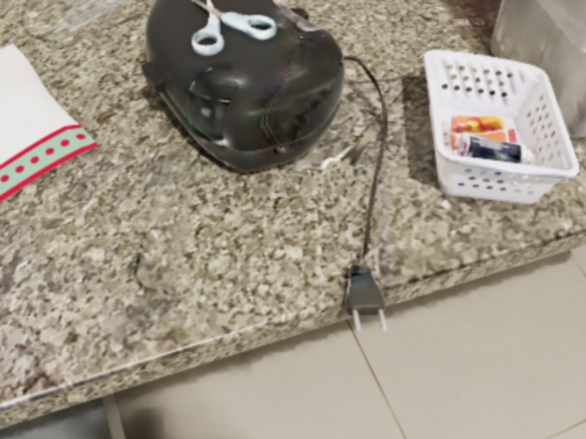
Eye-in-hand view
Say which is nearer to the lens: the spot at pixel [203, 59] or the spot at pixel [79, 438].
spot at pixel [203, 59]
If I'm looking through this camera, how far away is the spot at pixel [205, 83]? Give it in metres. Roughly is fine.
0.47
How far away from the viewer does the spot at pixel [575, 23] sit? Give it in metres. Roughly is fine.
0.49
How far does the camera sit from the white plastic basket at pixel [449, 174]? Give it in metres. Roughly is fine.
0.48
